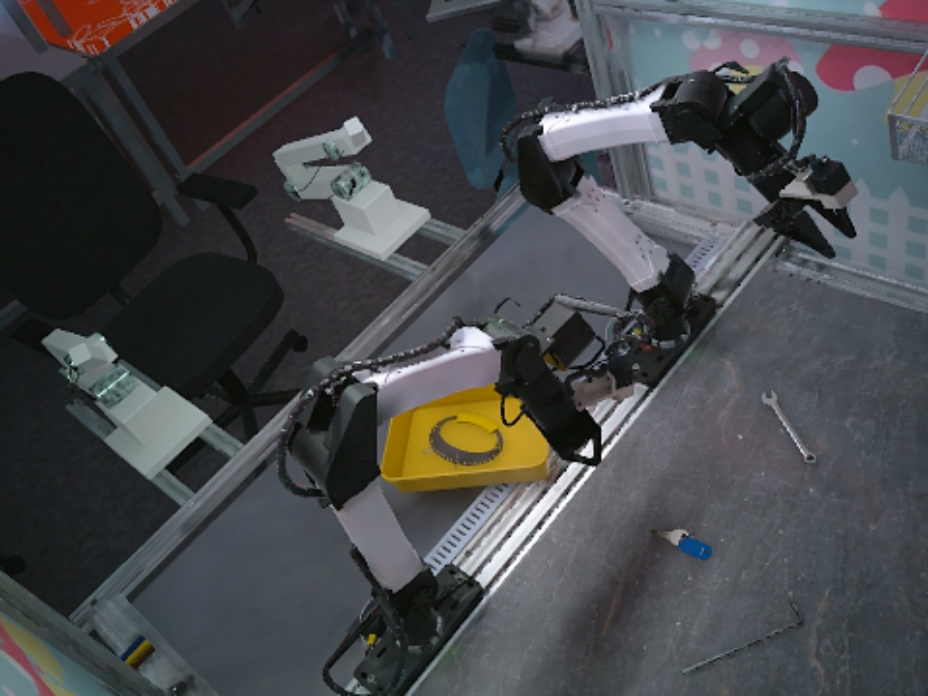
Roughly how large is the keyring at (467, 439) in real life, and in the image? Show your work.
True size ≈ 11.7 cm
Opposite edges: (431, 446), (500, 433)
Size in the image = √((500 − 431)² + (446 − 433)²) = 70 px
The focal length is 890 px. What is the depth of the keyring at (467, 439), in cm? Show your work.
Depth = focal length × true size ÷ size in the image = 890 × 11.7 ÷ 70 = 148.8 cm
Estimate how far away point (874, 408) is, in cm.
126.0
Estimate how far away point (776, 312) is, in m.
1.43
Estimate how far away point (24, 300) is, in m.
2.25
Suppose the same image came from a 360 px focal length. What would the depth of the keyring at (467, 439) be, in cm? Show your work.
Depth = focal length × true size ÷ size in the image = 360 × 11.7 ÷ 70 = 60.2 cm
